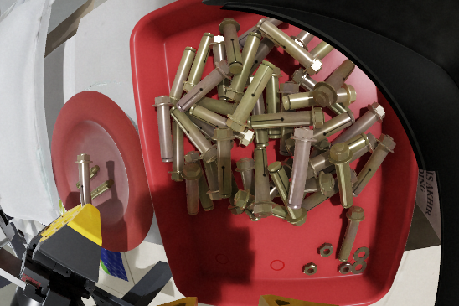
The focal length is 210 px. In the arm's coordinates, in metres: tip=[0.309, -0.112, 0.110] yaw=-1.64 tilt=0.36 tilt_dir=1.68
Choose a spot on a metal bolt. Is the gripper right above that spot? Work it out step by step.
Metal bolt: at (358, 211)
Spot straight below the gripper: (262, 206)
Error right in the image: about 0.090 m
Error up in the image: about 0.008 m, ignoring height (the point only appears below the landing spot because of the viewpoint)
Image right, in the arm's axes = (cos(yaw), sin(yaw)) = (cos(-1.64), sin(-1.64)) = (-0.069, -0.998)
Image up, in the arm's axes = (-sin(yaw), cos(yaw)) = (0.998, -0.069)
Move = error right * image right + error up * image up = 0.090 * (-0.069, -0.998) + 0.008 * (0.998, -0.069) = (0.002, -0.090) m
New position = tip + move = (0.309, -0.112) + (0.002, -0.090) = (0.311, -0.202) m
Distance to move = sqrt(0.002^2 + (-0.090)^2) = 0.090 m
Lined up (within 0.02 m)? 0.090 >= 0.02, so no
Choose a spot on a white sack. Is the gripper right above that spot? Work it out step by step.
White sack: at (22, 157)
Spot straight below the gripper: (262, 206)
Error right in the image: about -0.324 m
Error up in the image: about 0.041 m
Image right, in the arm's axes = (cos(yaw), sin(yaw)) = (cos(-1.64), sin(-1.64)) = (-0.069, -0.998)
Image up, in the arm's axes = (-sin(yaw), cos(yaw)) = (0.998, -0.069)
Move = error right * image right + error up * image up = -0.324 * (-0.069, -0.998) + 0.041 * (0.998, -0.069) = (0.063, 0.321) m
New position = tip + move = (0.309, -0.112) + (0.063, 0.321) = (0.372, 0.209) m
Distance to move = sqrt(0.063^2 + 0.321^2) = 0.327 m
Lined up (within 0.02 m)? 0.327 >= 0.02, so no
